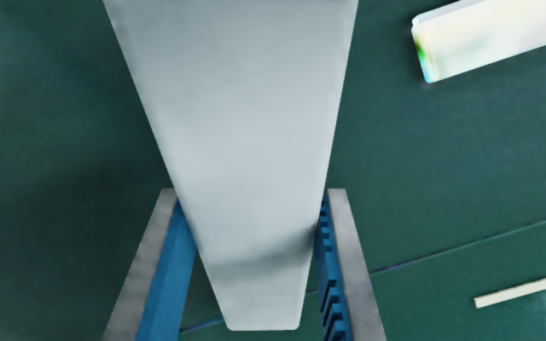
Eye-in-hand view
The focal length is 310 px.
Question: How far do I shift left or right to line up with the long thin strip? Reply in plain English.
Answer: Just about 13.8 centimetres to the right.

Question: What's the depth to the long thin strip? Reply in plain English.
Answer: The depth is 18.6 centimetres.

